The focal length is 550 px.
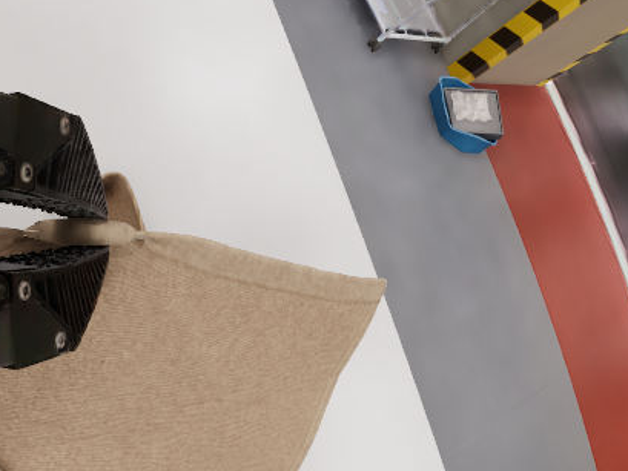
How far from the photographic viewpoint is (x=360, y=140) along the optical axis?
1745 millimetres

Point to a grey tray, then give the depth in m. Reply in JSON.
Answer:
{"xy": [485, 131], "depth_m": 2.001}

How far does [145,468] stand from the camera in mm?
282

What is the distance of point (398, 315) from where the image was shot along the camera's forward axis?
1.598 meters

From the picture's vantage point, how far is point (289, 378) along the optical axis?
0.322m

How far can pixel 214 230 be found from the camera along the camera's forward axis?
18.05 inches

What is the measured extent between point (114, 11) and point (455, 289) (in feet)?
4.943

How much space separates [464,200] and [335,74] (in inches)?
25.49

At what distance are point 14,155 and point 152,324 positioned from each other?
0.133 meters

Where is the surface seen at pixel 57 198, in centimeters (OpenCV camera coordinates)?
(-7.2, -1.0, 14.3)

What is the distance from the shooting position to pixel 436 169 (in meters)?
1.913

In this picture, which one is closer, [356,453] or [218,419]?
[218,419]

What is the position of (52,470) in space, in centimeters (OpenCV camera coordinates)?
(-13.6, 12.6, 25.1)

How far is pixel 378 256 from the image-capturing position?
1.628 meters

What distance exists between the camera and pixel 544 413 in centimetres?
183.6

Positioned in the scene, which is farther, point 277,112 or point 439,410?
point 439,410

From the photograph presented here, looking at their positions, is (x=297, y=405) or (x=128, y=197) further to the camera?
(x=128, y=197)

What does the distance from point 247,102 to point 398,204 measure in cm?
127.0

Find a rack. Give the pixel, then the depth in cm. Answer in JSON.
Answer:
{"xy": [387, 6], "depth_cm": 195.5}
